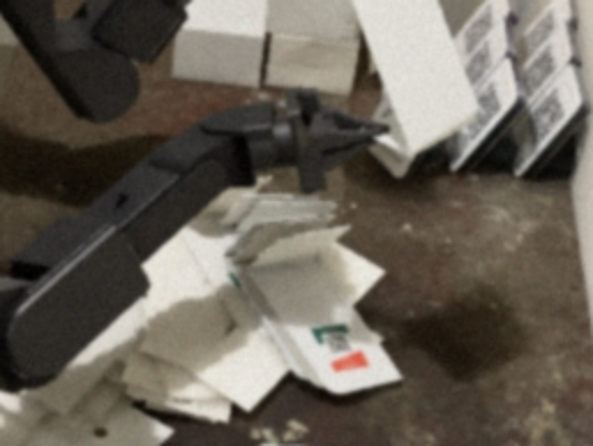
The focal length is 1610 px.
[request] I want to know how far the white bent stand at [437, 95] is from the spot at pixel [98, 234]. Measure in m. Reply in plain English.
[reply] That's roughly 0.38m.
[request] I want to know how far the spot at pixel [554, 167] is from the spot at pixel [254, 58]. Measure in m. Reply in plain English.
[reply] That's roughly 0.44m.
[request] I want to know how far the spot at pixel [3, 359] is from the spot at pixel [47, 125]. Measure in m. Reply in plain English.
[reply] That's roughly 0.67m.
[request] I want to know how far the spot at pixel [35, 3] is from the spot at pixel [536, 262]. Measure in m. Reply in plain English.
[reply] That's roughly 0.70m.
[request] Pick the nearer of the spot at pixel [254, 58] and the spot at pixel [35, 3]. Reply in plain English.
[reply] The spot at pixel [35, 3], I think.
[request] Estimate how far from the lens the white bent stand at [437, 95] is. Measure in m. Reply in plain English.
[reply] I'd estimate 1.68m.
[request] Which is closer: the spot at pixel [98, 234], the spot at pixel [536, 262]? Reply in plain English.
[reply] Pretty sure it's the spot at pixel [98, 234].
